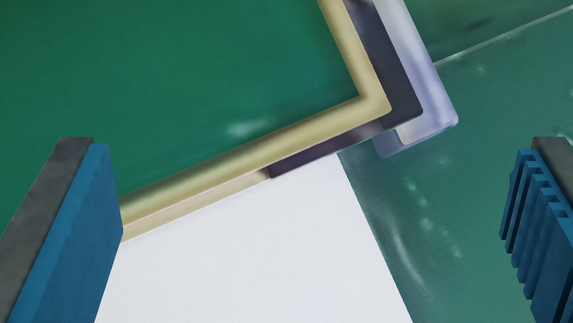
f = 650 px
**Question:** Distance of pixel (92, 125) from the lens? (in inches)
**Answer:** 12.3 in

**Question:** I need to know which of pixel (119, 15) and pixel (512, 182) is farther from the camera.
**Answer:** pixel (119, 15)

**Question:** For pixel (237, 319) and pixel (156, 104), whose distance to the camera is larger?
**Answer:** pixel (237, 319)

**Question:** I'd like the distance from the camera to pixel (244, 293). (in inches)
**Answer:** 15.5 in

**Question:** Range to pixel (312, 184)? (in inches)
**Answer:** 16.1 in

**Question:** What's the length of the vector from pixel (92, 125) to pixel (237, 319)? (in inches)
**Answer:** 6.0 in

